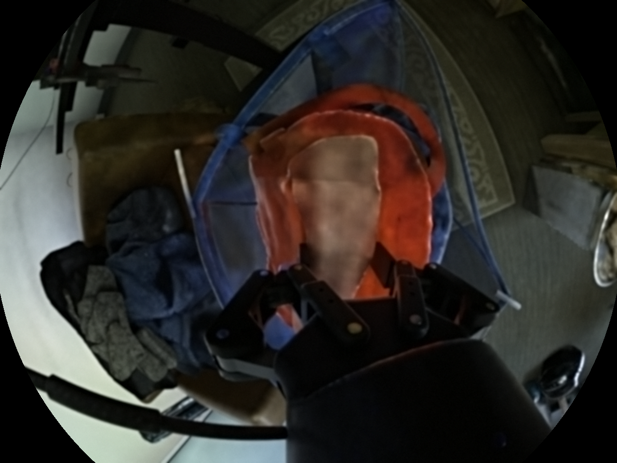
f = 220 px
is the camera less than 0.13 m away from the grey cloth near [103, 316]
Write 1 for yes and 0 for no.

0

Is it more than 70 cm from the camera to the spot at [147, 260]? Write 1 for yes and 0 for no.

0

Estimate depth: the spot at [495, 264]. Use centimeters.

I'd estimate 14.0 cm.

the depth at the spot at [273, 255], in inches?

Maybe 9.0 in.

